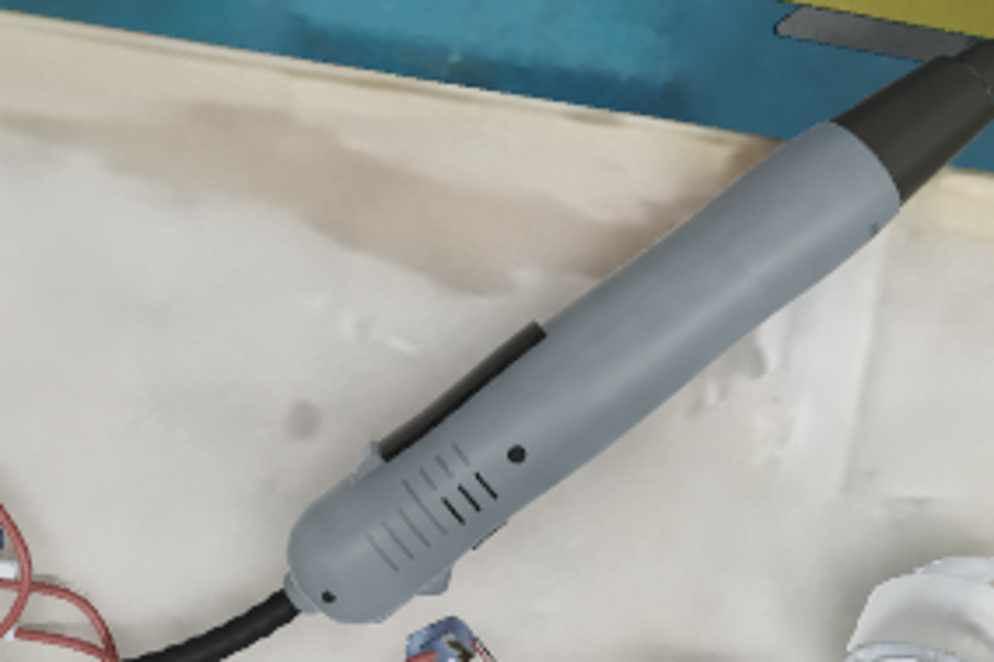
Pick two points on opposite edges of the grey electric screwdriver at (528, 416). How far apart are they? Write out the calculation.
True size ≈ 23.0 cm
Edges: (244, 651), (988, 38)
Apparent size = √((988 - 244)² + (651 - 38)²) = 964 px
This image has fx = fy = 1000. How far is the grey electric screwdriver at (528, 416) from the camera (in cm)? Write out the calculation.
Distance from the camera = focal length × true size / apparent size = 1000 × 23.0 / 964 = 23.9 cm
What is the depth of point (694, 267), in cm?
22.9
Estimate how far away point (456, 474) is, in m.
0.24
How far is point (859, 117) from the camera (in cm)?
22.9
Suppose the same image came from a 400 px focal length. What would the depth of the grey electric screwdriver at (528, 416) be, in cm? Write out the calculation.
Distance from the camera = focal length × true size / apparent size = 400 × 23.0 / 964 = 9.5 cm
